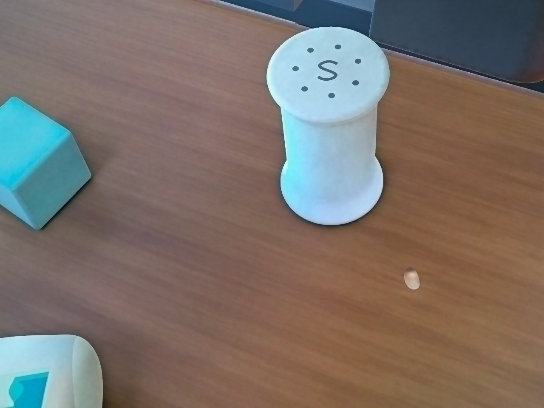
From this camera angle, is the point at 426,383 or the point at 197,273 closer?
the point at 426,383

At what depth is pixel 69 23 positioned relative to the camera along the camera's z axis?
0.929ft

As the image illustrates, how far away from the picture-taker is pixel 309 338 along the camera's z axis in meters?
0.216

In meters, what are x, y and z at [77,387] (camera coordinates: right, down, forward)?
(-0.043, 0.041, 0.187)

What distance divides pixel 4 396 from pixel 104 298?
0.049m

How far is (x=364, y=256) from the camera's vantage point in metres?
0.228

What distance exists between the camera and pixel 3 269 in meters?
0.235

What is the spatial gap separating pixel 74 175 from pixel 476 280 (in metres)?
0.116

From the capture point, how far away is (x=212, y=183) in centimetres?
24.4

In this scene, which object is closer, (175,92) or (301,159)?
(301,159)

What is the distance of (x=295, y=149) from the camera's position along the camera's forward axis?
0.213 metres

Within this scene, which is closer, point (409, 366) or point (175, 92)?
point (409, 366)

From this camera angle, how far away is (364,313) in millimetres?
219

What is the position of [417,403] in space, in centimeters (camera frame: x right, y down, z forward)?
(3.6, 4.9, 20.5)

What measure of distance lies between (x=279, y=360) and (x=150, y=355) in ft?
0.111

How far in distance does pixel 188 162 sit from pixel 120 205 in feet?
0.078

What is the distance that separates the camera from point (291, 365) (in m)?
0.213
